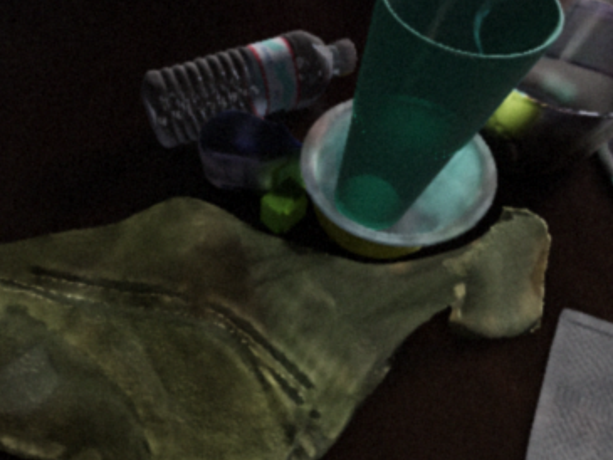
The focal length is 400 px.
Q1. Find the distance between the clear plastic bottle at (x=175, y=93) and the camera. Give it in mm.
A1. About 321 millimeters.

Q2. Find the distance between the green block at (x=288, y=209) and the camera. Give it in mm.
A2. About 311 millimeters.

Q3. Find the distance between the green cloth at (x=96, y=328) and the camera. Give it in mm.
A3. About 223 millimeters.

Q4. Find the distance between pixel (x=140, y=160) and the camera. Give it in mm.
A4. About 357 millimeters.

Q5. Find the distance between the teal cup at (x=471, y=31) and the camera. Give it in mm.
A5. About 266 millimeters.

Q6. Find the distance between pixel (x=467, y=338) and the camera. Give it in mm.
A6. About 303 millimeters.

